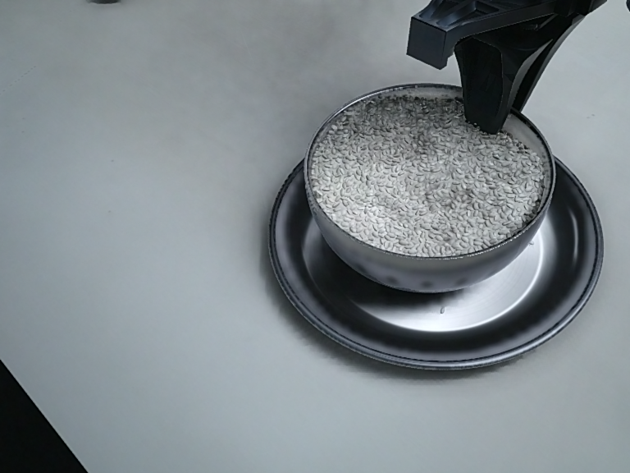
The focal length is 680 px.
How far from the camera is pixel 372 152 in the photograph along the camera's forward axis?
1.309ft

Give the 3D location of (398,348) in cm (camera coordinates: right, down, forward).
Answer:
(4.5, 6.1, 37.2)

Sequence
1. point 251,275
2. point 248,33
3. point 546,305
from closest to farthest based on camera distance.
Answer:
point 546,305
point 251,275
point 248,33

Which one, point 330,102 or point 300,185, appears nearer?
point 300,185

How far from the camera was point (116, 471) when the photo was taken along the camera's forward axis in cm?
34.6

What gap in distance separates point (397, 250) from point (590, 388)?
0.406 feet

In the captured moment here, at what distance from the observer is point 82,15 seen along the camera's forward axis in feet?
2.038

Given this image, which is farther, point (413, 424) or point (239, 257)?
point (239, 257)

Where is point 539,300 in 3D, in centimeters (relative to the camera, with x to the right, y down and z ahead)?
(12.8, 3.6, 38.8)

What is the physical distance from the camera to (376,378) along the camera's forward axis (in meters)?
0.369

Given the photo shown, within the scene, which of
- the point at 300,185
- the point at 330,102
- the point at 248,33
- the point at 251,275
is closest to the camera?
the point at 251,275

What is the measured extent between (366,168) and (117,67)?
0.923 ft

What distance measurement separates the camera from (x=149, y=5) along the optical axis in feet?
2.044

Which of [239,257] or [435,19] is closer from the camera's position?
[435,19]

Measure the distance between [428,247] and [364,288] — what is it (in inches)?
2.52

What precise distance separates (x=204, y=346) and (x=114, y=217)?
0.411 ft

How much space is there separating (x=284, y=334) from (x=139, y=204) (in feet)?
0.488

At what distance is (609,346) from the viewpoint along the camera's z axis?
0.370m

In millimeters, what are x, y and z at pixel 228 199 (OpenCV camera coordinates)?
(-59, -25, 461)

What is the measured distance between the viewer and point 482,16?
12.10 inches

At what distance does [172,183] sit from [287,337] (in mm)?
152

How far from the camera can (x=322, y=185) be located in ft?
1.233

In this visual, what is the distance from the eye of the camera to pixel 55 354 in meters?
0.393
